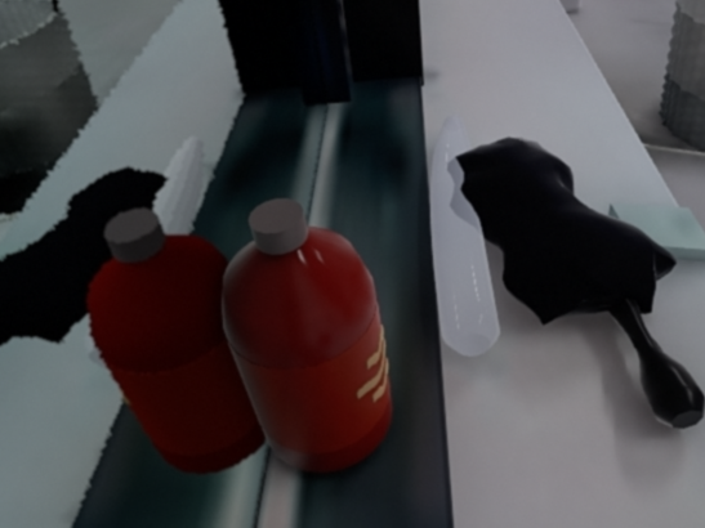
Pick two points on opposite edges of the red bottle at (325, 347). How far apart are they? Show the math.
Actual size: about 9.6 cm
Edge pixels: (238, 370), (383, 333)
Apparent size = sqrt((383 - 238)^2 + (370 - 333)^2) = 150 px
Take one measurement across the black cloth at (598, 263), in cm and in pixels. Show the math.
Actual size: about 11.7 cm
Edge pixels: (548, 323), (632, 224)
Apparent size = sqrt((632 - 548)^2 + (323 - 224)^2) = 130 px
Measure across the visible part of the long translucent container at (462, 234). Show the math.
Actual size: about 4.8 cm
Edge pixels: (431, 240), (481, 232)
Apparent size = sqrt((481 - 431)^2 + (240 - 232)^2) = 51 px
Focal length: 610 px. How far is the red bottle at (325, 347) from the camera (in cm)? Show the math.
Depth = focal length * actual size / apparent size = 610 * 9.6 / 150 = 39.0 cm
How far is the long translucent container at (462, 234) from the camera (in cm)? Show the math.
Depth = focal length * actual size / apparent size = 610 * 4.8 / 51 = 57.4 cm
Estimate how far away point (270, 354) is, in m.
0.355
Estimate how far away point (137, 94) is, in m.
0.285
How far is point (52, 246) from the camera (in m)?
0.213
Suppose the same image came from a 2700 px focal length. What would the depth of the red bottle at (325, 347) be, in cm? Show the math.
Depth = focal length * actual size / apparent size = 2700 * 9.6 / 150 = 172.8 cm
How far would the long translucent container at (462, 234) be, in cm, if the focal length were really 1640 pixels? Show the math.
Depth = focal length * actual size / apparent size = 1640 * 4.8 / 51 = 154.4 cm
